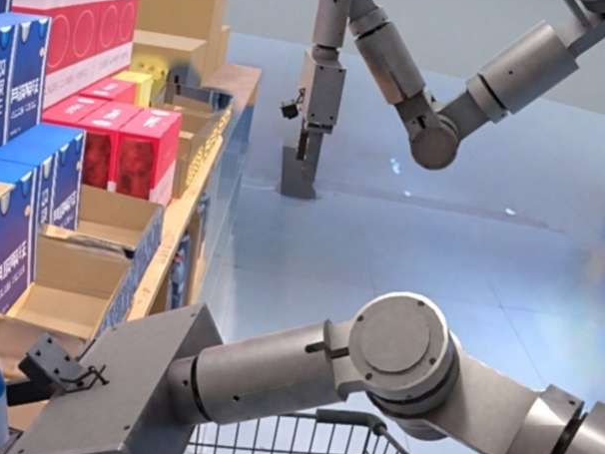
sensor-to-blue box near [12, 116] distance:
84.3 centimetres
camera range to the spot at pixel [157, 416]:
34.8 centimetres
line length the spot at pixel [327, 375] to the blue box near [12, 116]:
68.7 centimetres
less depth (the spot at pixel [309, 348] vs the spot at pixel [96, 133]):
the spot at pixel [309, 348]
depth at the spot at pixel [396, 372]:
33.8 centimetres
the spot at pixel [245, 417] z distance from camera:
36.2 centimetres
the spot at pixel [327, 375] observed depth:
34.2 centimetres
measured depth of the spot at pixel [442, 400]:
36.7 centimetres
